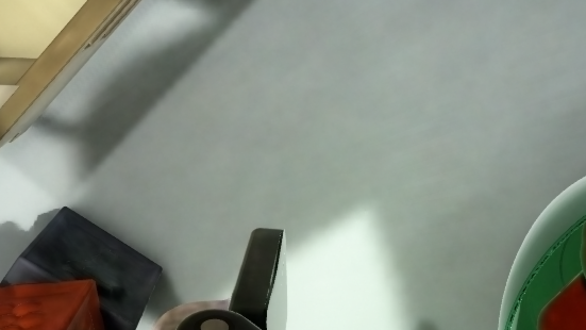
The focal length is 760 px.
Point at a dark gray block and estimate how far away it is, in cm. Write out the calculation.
Pixel: (63, 260)
Edges: (28, 245), (147, 301)
Span in pixels = sqrt((147 - 28)**2 + (301 - 245)**2) = 132 px
Physical span ~ 5.4 cm
Distance from the camera = focal length * physical span / span in pixels = 760 * 5.4 / 132 = 31.1 cm
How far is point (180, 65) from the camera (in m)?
0.326
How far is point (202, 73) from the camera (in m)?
0.327
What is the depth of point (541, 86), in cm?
33.0
